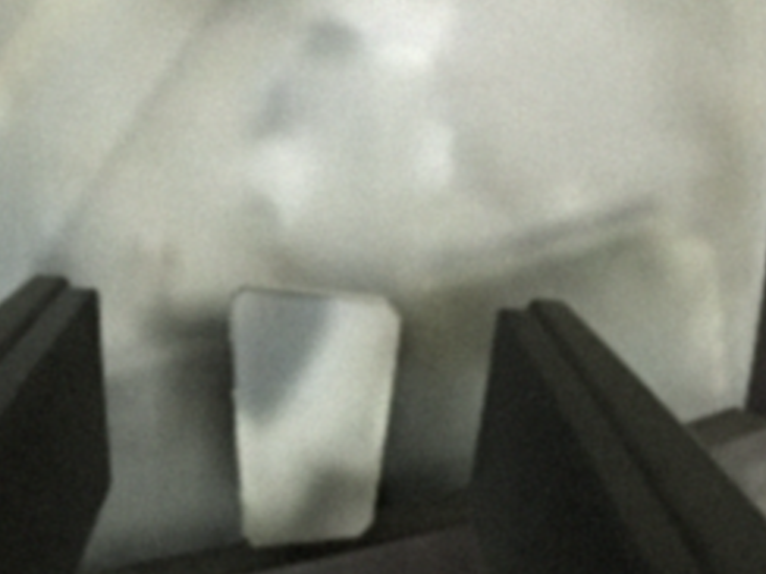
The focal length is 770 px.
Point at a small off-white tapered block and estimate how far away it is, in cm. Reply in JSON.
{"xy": [306, 349], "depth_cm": 9.8}
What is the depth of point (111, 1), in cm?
10.6
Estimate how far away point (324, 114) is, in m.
0.107
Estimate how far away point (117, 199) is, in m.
0.108
